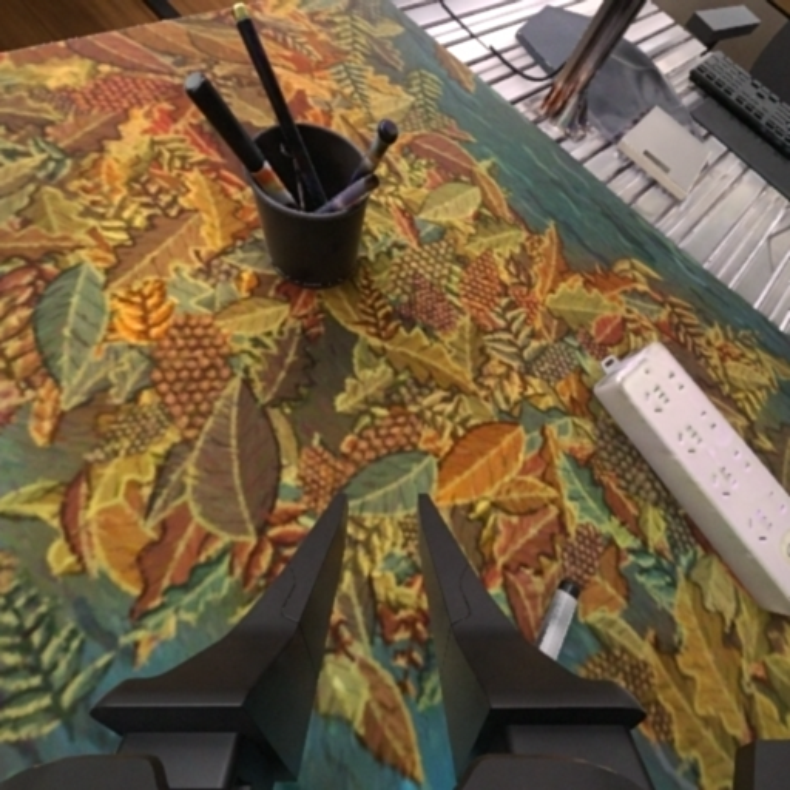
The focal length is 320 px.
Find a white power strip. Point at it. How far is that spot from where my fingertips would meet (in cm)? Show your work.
Where the fingertips would meet: at (382, 502), depth ≈ 13.1 cm
White power strip: at (719, 465), depth ≈ 27.6 cm
Forward = object depth - fingertip depth = 27.6 - 13.1 = 14.5 cm
Right of the fingertips ≈ 28.1 cm
Down from the fingertips ≈ 1.7 cm
Total distance = √(forward² + right² + down²) = √(14.5² + 28.1² + 1.7²) = 31.7 cm
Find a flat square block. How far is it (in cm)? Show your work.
Position in the image: (678, 165)
Opposite edges: (635, 125), (697, 176)
Size in pixels = √((697 - 635)² + (176 - 125)²) = 80 px
True size ≈ 10.8 cm
Distance from the camera = focal length · true size / size in pixels = 320 · 10.8 / 80 = 43.2 cm
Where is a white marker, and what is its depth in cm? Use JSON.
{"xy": [550, 642], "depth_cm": 21.9}
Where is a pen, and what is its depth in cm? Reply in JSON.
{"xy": [388, 136], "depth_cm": 16.7}
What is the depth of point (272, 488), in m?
0.23
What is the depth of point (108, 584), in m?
0.19
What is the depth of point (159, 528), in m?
0.20
